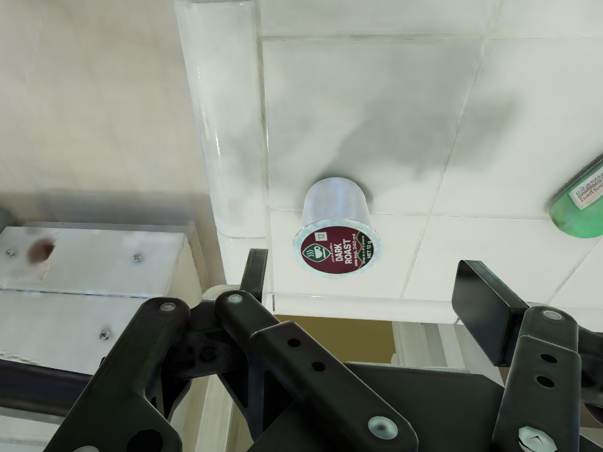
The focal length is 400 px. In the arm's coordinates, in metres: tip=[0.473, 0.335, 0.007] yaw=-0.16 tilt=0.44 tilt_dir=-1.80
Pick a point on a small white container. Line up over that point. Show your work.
Small white container: at (330, 213)
Going straight down, the gripper lands at: (346, 150)
Error right in the image: about -0.008 m
Error up in the image: about -0.017 m
Image right, in the arm's axes = (cos(yaw), sin(yaw)) = (cos(-0.16), sin(-0.16)) = (0.987, -0.159)
Image up, in the arm's axes = (-sin(yaw), cos(yaw)) = (0.159, 0.987)
Move = error right * image right + error up * image up = -0.008 * (0.987, -0.159) + (-0.017) * (0.159, 0.987) = (-0.011, -0.016) m
Goal = tip + move = (0.473, 0.335) + (-0.011, -0.016) = (0.462, 0.319) m
Distance to move = sqrt((-0.011)^2 + (-0.016)^2) = 0.019 m
Lined up before the move (within 0.02 m)? 0.019 < 0.02, so yes
